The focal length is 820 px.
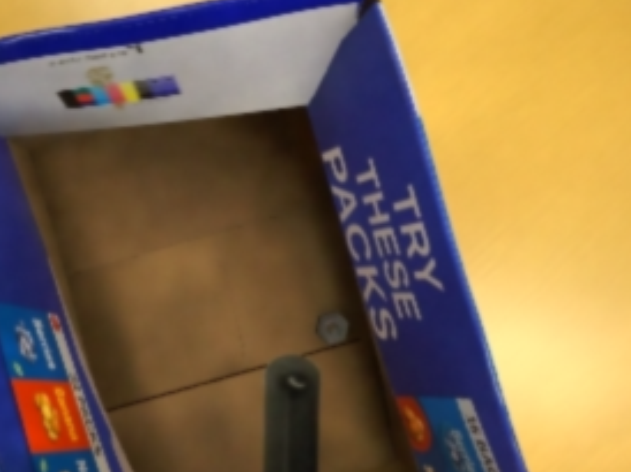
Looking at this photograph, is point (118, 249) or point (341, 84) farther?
point (118, 249)

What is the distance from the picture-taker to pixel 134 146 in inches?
18.37

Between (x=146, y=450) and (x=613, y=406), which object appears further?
(x=613, y=406)

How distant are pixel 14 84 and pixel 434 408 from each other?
0.600 ft

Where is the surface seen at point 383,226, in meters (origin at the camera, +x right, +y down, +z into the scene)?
(0.023, -0.003, 0.290)

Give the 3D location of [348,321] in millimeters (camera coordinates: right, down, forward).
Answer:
(19, 50, 486)

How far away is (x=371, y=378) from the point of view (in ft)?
1.600

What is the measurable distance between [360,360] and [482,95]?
0.172 meters

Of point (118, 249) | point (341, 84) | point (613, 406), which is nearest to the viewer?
point (341, 84)

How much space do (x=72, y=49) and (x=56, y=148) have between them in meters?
0.225

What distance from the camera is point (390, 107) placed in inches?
10.38

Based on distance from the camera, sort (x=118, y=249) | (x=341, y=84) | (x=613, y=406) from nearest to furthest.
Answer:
(x=341, y=84), (x=118, y=249), (x=613, y=406)

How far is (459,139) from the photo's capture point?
49.3 cm

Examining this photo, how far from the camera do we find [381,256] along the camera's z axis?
29.8cm

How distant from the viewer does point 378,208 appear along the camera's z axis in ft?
0.948

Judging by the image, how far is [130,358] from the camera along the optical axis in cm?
47.1

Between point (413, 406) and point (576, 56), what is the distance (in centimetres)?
28.0

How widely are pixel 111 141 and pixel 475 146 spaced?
0.213 metres

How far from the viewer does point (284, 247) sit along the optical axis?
48.0 cm

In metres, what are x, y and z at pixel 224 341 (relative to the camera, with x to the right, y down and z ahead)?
(-0.053, 0.062, 0.478)

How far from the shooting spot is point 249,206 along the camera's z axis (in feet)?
1.561

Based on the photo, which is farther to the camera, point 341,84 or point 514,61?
point 514,61

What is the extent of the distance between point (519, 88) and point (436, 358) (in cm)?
26.0
